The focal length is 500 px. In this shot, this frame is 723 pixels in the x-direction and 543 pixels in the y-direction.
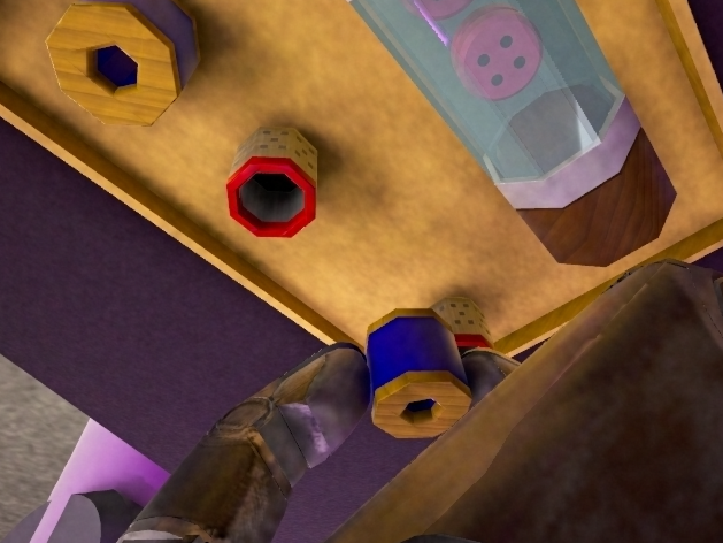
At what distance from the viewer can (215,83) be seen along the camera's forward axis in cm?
11.4

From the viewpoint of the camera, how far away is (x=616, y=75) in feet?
0.385

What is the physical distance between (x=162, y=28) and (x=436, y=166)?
70 millimetres

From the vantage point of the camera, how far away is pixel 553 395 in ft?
0.073

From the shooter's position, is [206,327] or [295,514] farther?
[295,514]

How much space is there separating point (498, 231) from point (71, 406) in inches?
60.11

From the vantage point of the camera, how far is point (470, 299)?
0.514 feet

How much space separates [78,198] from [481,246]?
114 mm

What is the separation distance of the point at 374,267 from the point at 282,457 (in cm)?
6.7

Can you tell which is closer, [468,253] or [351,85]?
[351,85]

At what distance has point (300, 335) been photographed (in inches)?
6.94

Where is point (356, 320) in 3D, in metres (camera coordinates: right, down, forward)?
(-0.002, 0.016, 0.166)

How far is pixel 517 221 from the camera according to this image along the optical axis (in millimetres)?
143

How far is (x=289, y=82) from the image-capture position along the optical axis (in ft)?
0.378

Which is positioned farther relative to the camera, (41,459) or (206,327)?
(41,459)

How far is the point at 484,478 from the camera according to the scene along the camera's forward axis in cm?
1.8

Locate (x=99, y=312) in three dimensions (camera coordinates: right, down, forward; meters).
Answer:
(-0.086, 0.013, 0.165)

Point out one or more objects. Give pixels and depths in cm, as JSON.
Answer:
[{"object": "stopper", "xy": [623, 200], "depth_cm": 10.4}, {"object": "thimble", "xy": [286, 189], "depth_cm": 12.6}, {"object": "reel", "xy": [400, 368], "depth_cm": 10.7}]
